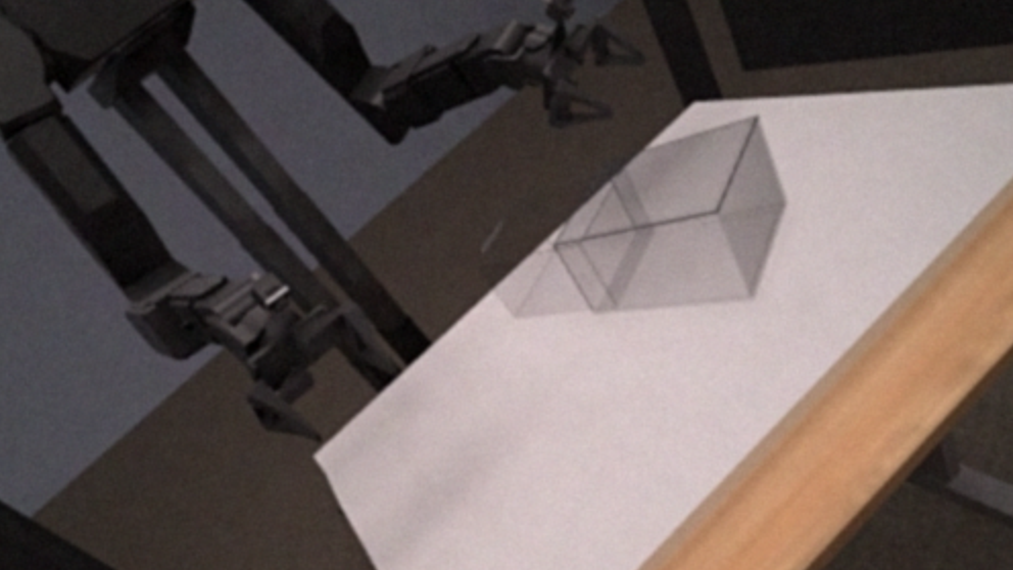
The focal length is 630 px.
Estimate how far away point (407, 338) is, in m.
1.345
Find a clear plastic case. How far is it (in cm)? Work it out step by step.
Position in the image: (662, 203)
Edge pixels: (565, 265), (785, 198)
Span in the image = √((785 - 565)² + (265 - 198)²) = 230 px
Physical span ≈ 24.2 cm
Depth = focal length · physical span / span in the image = 630 · 24.2 / 230 = 66.3 cm
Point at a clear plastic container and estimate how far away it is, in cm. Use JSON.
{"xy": [521, 252], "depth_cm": 86.2}
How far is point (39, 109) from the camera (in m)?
0.800
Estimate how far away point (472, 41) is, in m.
0.896
